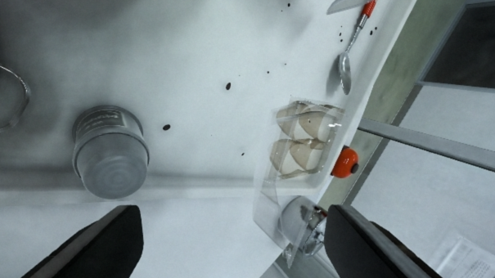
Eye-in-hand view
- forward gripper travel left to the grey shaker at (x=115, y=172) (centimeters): 2
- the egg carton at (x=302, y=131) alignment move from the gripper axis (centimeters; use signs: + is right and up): [+4, +3]
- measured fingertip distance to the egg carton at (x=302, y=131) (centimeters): 6
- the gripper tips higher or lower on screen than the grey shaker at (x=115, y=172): lower
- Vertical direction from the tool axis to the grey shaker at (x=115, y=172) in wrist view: up
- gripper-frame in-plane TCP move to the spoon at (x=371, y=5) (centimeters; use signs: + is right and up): [+18, +17]
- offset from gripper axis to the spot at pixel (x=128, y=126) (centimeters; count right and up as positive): [-7, +3]
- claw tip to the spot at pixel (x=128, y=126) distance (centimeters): 9
